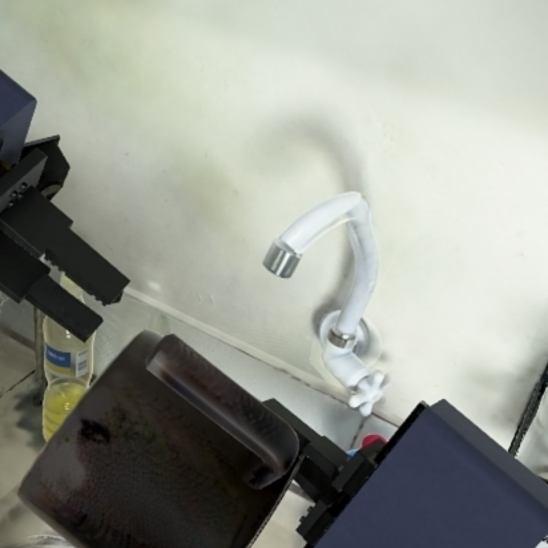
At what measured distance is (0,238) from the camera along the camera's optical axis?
40.6 centimetres

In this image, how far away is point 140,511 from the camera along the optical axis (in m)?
0.413

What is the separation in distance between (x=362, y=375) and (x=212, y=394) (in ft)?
1.225

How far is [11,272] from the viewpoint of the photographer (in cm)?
40.0

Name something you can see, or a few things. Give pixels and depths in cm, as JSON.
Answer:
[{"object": "metal dish rack", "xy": [39, 371], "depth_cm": 100.2}, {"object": "dark pot", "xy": [108, 476], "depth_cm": 41.4}, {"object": "white tap spout", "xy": [303, 226], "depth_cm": 56.3}]

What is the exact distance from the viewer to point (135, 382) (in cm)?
43.1

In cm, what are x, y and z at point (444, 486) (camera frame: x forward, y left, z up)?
(39.4, -8.7, -10.8)

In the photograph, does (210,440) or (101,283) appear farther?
(210,440)

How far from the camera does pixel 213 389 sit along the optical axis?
0.392 m

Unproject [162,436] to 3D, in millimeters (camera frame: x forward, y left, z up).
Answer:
(421, 60, -88)

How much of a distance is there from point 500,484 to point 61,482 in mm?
230

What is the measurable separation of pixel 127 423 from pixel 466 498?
0.181 metres

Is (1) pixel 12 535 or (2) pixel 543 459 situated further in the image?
(1) pixel 12 535

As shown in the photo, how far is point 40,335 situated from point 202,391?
2.084ft

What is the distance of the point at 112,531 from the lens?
419 millimetres

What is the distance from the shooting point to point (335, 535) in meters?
0.421

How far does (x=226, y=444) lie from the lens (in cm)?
42.9

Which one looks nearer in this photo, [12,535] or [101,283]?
[101,283]
